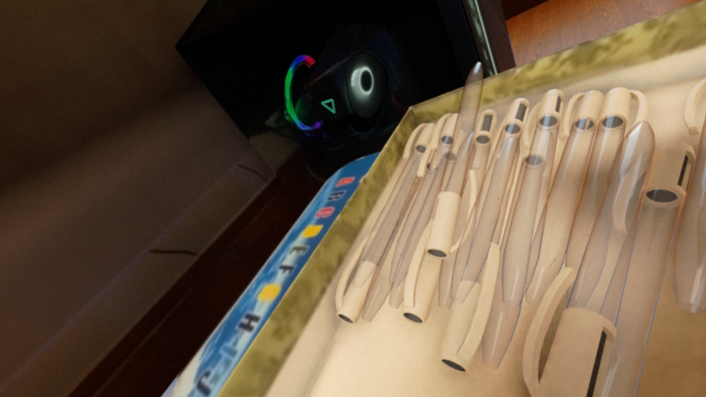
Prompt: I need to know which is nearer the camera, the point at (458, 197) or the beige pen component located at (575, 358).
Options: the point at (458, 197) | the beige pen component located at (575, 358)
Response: the beige pen component located at (575, 358)

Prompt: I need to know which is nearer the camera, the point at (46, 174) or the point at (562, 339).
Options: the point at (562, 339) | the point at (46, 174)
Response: the point at (562, 339)

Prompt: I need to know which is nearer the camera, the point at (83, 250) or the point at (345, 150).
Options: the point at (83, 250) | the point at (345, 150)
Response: the point at (83, 250)

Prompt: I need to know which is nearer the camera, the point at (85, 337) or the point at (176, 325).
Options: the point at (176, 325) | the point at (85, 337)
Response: the point at (85, 337)

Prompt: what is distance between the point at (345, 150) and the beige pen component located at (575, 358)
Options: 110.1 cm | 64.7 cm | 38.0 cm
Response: 64.7 cm

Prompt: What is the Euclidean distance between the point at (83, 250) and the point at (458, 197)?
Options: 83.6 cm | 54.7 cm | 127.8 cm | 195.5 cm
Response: 54.7 cm

